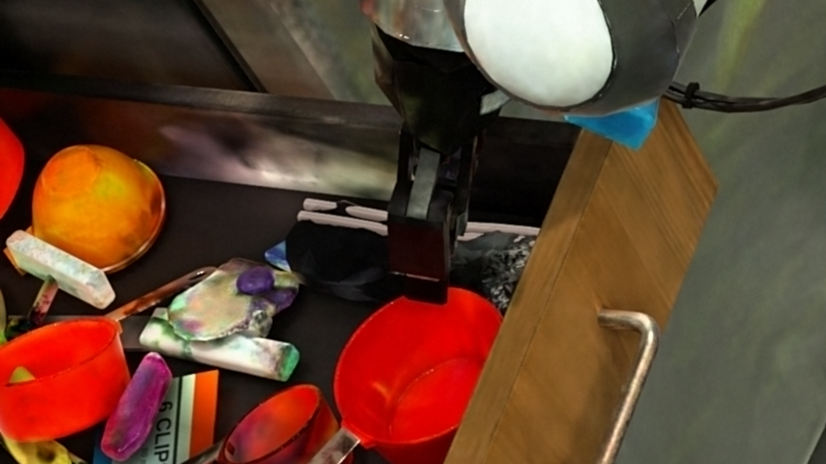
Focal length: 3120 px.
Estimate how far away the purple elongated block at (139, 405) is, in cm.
161.7
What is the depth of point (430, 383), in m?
1.568
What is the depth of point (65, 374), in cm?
157.6
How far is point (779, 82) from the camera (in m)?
2.102
